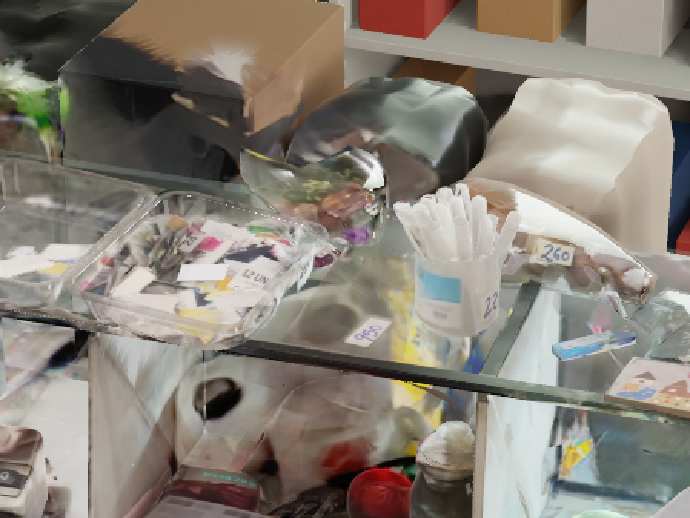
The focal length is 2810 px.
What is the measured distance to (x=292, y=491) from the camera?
280.7 centimetres

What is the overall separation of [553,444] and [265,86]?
475 millimetres

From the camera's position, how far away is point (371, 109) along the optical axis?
293.9 cm

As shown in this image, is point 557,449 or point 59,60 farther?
point 59,60

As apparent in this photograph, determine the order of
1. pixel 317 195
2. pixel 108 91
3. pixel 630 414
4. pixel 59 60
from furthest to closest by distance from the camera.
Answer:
1. pixel 59 60
2. pixel 108 91
3. pixel 317 195
4. pixel 630 414

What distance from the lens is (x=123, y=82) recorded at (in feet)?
9.532

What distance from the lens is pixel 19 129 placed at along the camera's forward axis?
3.025m

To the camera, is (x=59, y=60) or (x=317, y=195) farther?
(x=59, y=60)

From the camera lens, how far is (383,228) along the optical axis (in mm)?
2706

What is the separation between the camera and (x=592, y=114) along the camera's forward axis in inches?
116.22

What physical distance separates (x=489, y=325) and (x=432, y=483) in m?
0.191

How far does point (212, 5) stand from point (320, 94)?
6.15 inches

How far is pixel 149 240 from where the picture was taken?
8.600ft

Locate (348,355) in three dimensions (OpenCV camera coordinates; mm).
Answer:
(3, 87, 2512)

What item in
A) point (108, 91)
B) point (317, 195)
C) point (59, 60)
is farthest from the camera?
point (59, 60)

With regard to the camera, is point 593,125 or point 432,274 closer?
point 432,274

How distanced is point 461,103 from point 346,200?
1.086 feet

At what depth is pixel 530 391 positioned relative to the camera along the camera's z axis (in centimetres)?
245.6

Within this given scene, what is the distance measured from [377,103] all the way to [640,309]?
1.618ft

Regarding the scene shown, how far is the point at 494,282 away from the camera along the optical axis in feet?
8.282

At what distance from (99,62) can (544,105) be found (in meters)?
0.474

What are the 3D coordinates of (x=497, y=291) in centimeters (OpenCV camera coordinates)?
(13.7, 2.9, 253.7)

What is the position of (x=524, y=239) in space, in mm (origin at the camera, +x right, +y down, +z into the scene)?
(167, -19, 2618)
